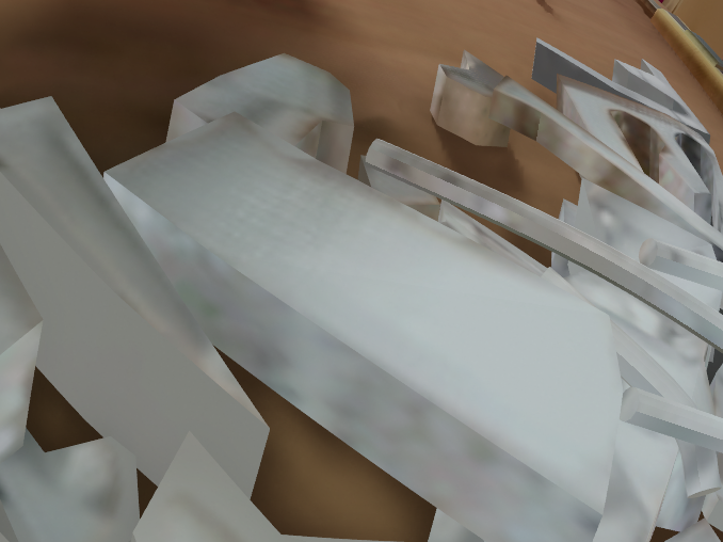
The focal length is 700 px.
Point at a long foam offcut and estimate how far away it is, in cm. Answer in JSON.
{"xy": [476, 362], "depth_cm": 6.3}
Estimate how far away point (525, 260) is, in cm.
9.5
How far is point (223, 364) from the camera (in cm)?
6.4
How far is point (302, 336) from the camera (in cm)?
6.7
